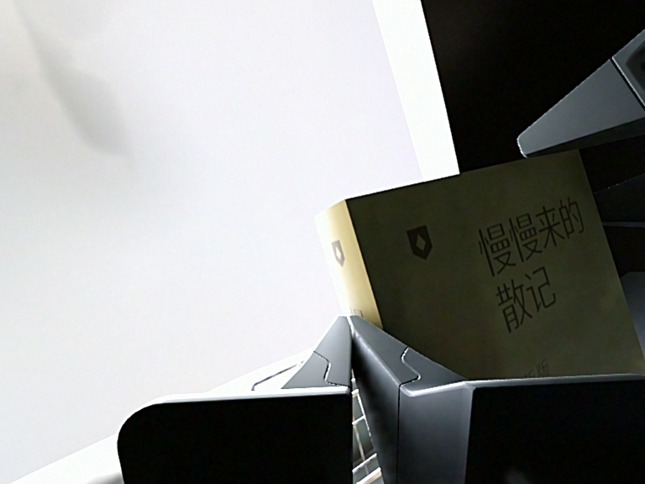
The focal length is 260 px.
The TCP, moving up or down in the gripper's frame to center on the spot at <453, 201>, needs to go 51 mm up.
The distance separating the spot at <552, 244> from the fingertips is 114 mm.
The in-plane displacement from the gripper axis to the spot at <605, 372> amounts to 137 mm to the right and 37 mm down.
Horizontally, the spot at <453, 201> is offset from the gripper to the right.
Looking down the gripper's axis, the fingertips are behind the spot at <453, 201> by 12 mm.
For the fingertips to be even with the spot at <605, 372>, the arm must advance 18 mm.
